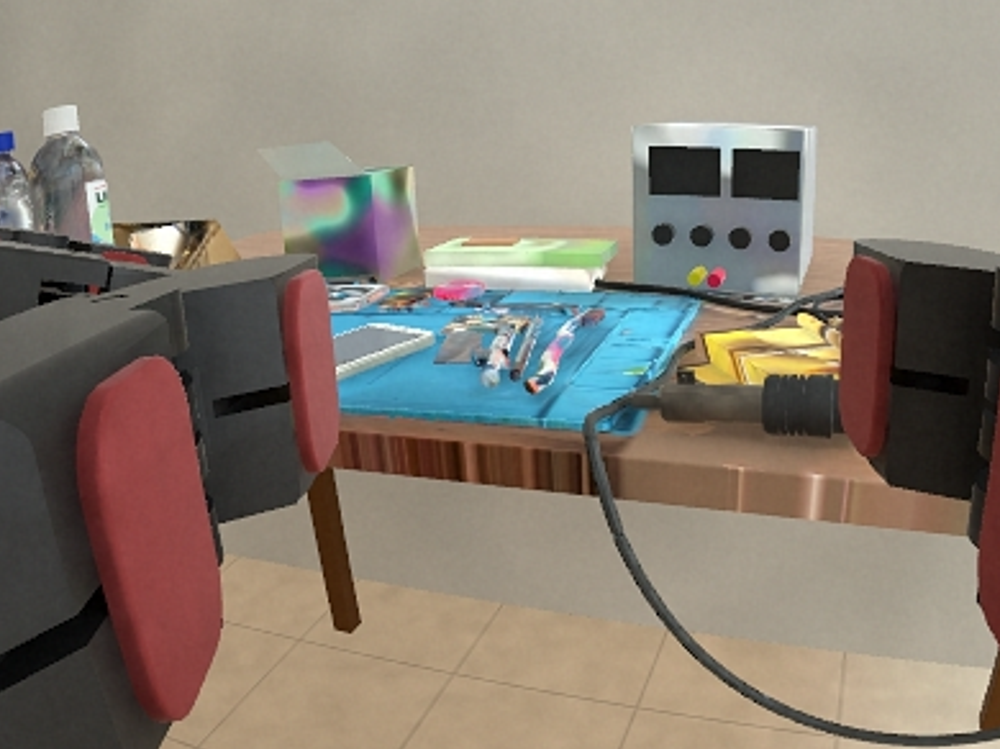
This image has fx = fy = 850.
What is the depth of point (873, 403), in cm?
13.6
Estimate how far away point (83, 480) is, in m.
0.06
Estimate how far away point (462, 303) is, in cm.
71.0
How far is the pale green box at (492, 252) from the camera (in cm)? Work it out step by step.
True size ≈ 18.1 cm
Endpoints: (425, 251), (615, 254)
Apparent size = √((615 − 425)² + (254 − 251)²) = 190 px
Depth = focal length × true size ÷ apparent size = 850 × 18.1 ÷ 190 = 81.0 cm
